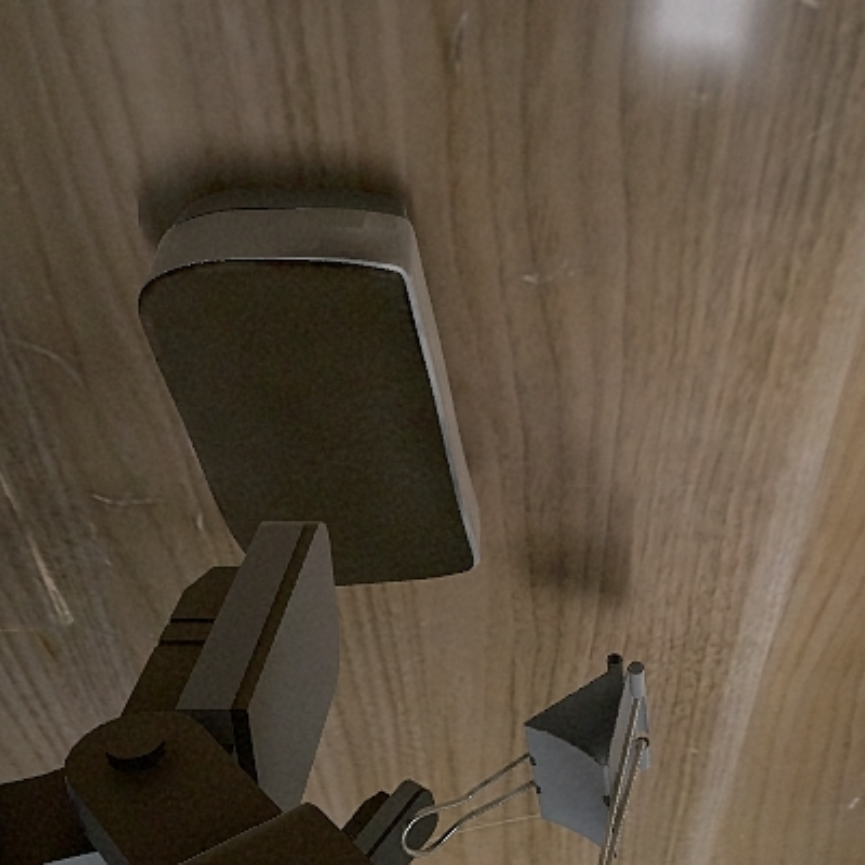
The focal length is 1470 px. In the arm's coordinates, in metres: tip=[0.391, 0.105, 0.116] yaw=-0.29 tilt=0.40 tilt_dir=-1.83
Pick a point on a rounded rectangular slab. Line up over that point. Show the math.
Rounded rectangular slab: pixel (301, 331)
Where the gripper would land: above the image
Offset right in the image ≈ -0.076 m
Offset up in the image ≈ -0.078 m
Image right, in the arm's axes = (cos(yaw), sin(yaw)) = (cos(-0.29), sin(-0.29)) = (0.958, -0.286)
Image up, in the arm's axes = (-sin(yaw), cos(yaw)) = (0.286, 0.958)
Move = offset right × image right + offset up × image up = -0.076 × (0.958, -0.286) + (-0.078) × (0.286, 0.958) = (-0.095, -0.053) m
New position = tip + move = (0.391, 0.105) + (-0.095, -0.053) = (0.296, 0.052) m
Length of the move = √((-0.095)² + (-0.053)²) = 0.109 m
Already lined up (within 0.02 m)? 0.109 ≥ 0.02, so no
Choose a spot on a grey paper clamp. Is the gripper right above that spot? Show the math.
Grey paper clamp: pixel (593, 751)
Where the gripper would land: above the image
Offset right in the image ≈ -0.018 m
Offset up in the image ≈ -0.224 m
Image right, in the arm's axes = (cos(yaw), sin(yaw)) = (cos(-0.29), sin(-0.29)) = (0.958, -0.286)
Image up, in the arm's axes = (-sin(yaw), cos(yaw)) = (0.286, 0.958)
Move = offset right × image right + offset up × image up = -0.018 × (0.958, -0.286) + (-0.224) × (0.286, 0.958) = (-0.081, -0.209) m
New position = tip + move = (0.391, 0.105) + (-0.081, -0.209) = (0.310, -0.104) m
Length of the move = √((-0.081)² + (-0.209)²) = 0.224 m
Lined up (within 0.02 m)? 0.224 ≥ 0.02, so no
